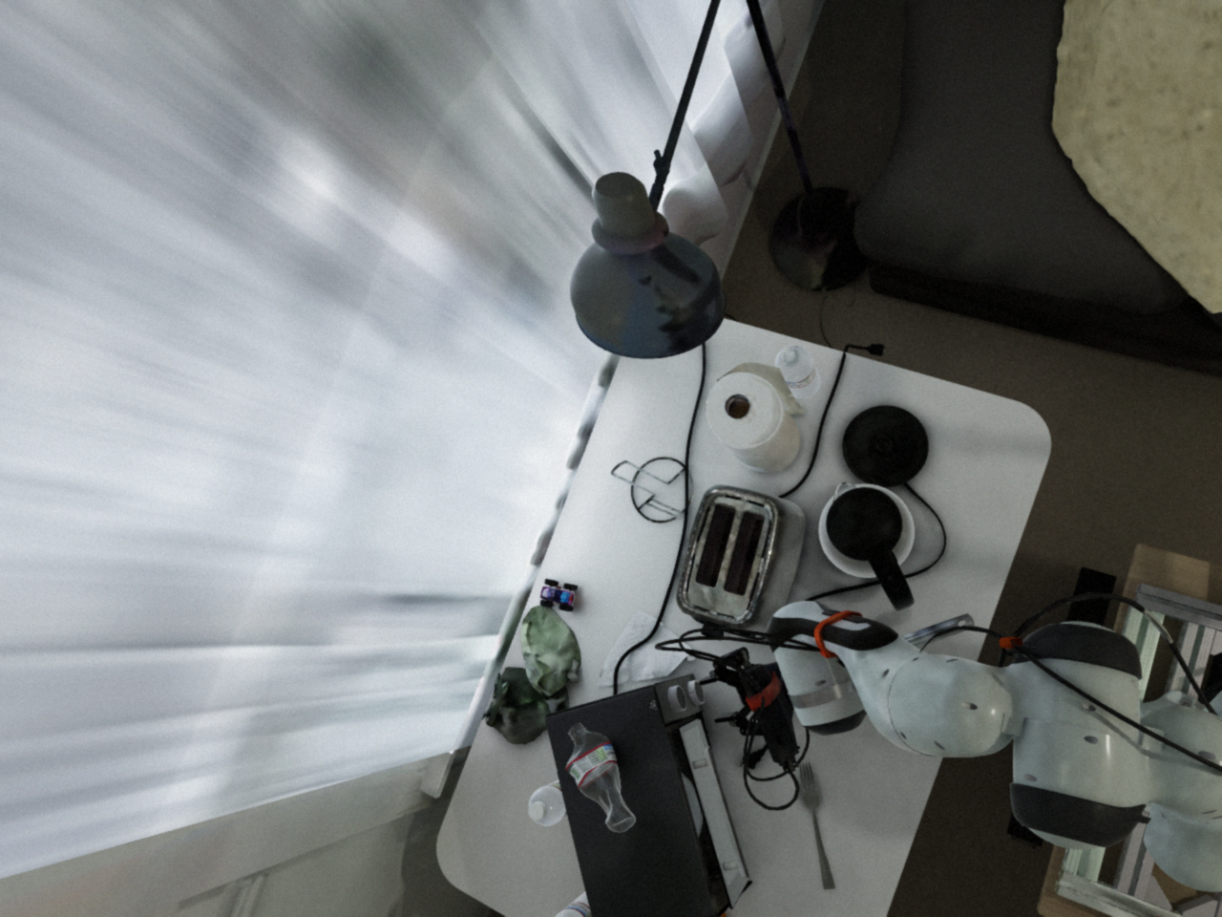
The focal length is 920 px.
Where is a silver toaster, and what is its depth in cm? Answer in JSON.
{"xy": [754, 545], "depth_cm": 160.5}
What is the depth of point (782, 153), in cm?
257.0
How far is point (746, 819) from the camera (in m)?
1.59
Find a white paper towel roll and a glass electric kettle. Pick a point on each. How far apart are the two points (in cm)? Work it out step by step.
White paper towel roll: pixel (757, 413), depth: about 142.2 cm
Glass electric kettle: pixel (874, 543), depth: about 141.4 cm
Offset in the image plane: about 27.0 cm
Depth offset = 142.2 - 141.4 = 0.8 cm
Total distance = sqrt(offset in the image plane^2 + depth offset^2) = sqrt(27.0^2 + 0.8^2) = 27.0 cm
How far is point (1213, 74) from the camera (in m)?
1.81
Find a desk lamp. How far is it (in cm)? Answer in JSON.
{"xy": [614, 306], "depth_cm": 116.7}
